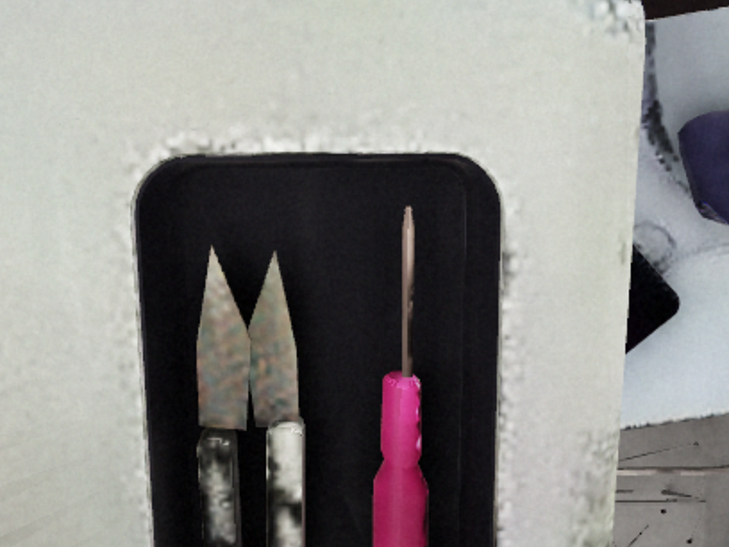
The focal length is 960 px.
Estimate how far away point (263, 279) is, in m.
0.195
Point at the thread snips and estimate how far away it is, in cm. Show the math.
Location: (231, 344)
Endpoints: (198, 457), (303, 456)
Apparent size = sqrt((303 - 198)**2 + (457 - 456)**2) = 105 px
Real size ~ 2.1 cm
Depth = focal length * real size / apparent size = 960 * 2.1 / 105 = 19.2 cm
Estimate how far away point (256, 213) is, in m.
0.192
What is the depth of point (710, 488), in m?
0.684
